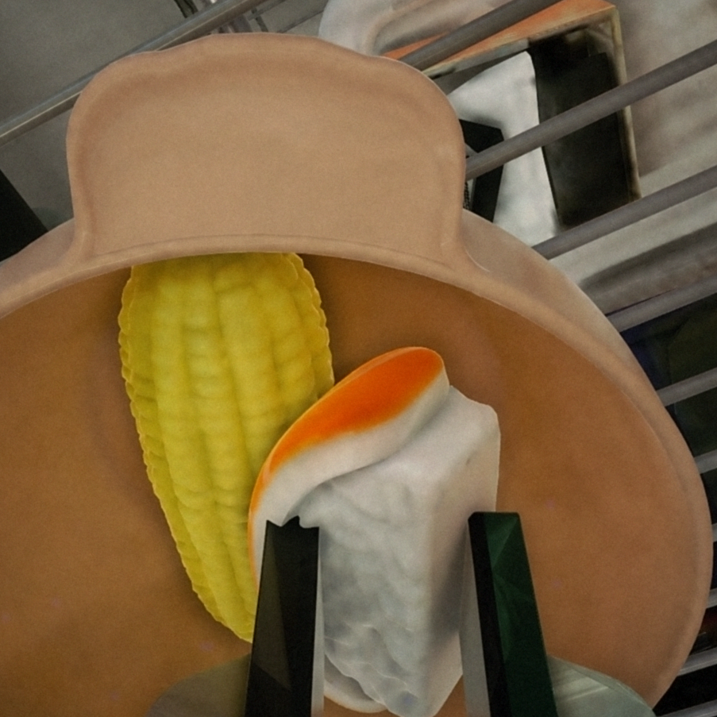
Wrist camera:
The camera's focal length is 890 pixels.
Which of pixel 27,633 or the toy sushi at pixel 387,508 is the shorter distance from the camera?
toy sushi at pixel 387,508
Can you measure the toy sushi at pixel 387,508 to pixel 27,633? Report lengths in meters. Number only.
0.083
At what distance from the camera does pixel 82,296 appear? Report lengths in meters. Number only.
0.146
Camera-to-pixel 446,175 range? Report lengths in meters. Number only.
0.092
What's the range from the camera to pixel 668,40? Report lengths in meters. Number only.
0.544
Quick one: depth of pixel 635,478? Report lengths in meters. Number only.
0.142
